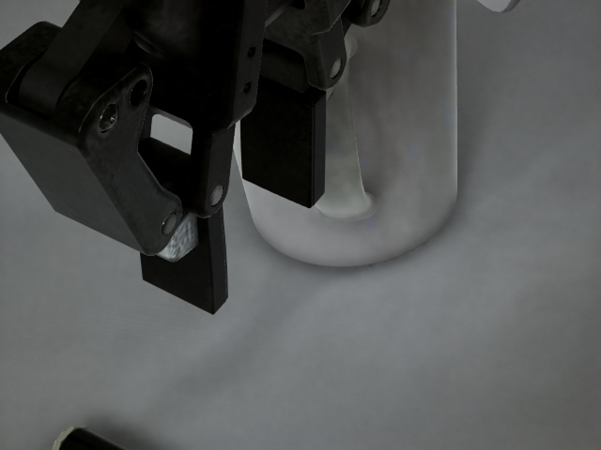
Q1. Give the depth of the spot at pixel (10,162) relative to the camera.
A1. That's 72.1 cm.

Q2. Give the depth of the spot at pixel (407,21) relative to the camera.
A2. That's 59.6 cm.

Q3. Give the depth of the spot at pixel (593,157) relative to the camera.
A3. That's 68.5 cm.

